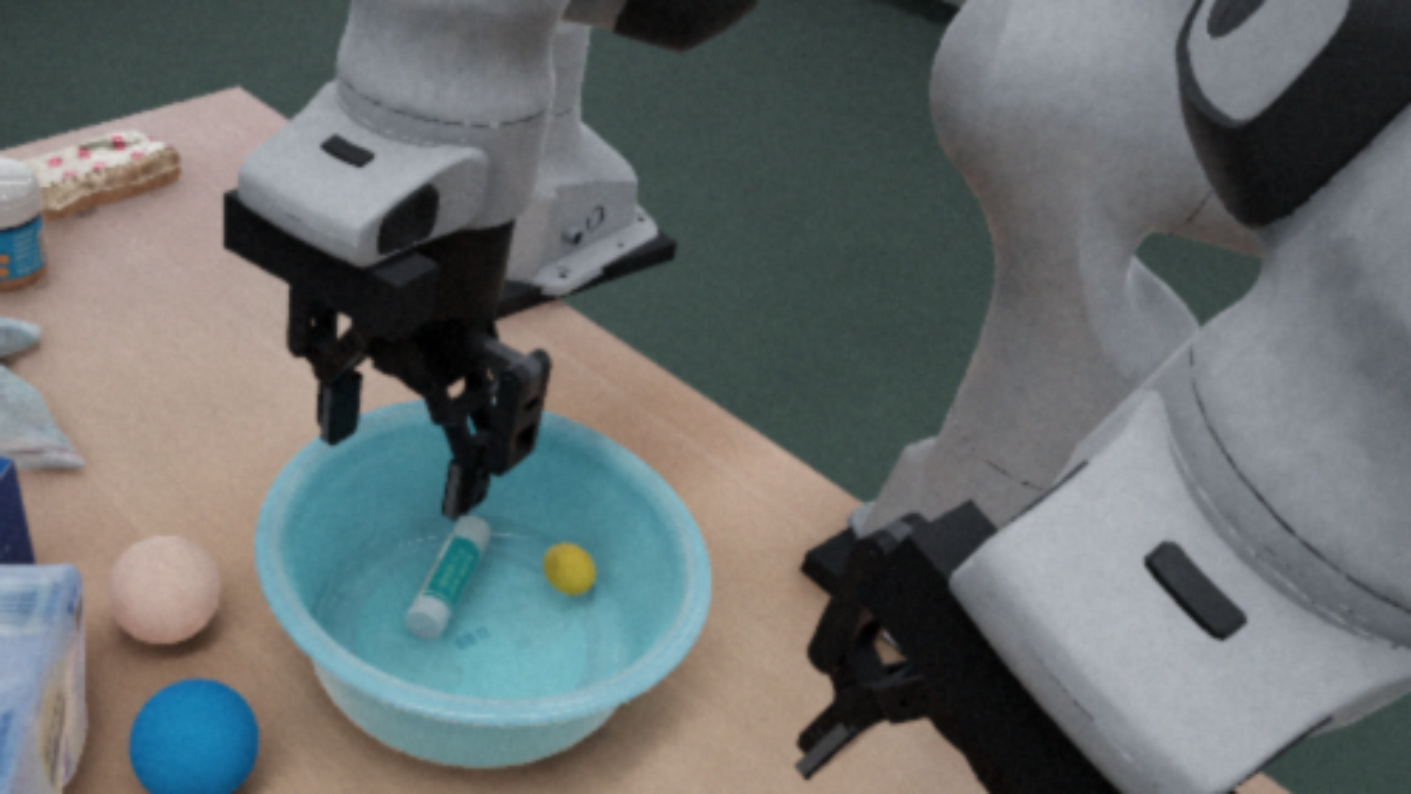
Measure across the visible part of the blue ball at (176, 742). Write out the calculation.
Physical span ≈ 5.9 cm
Edges: (131, 742), (257, 742)
Span in the image = 257 − 131 = 126 px
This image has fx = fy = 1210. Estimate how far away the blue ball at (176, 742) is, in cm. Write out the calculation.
Depth = focal length × physical span ÷ span in the image = 1210 × 5.9 ÷ 126 = 56.7 cm
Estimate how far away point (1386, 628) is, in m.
0.241
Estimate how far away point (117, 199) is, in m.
1.041
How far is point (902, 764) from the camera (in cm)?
69.2
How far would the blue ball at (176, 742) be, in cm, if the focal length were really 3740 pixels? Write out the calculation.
Depth = focal length × physical span ÷ span in the image = 3740 × 5.9 ÷ 126 = 175.1 cm
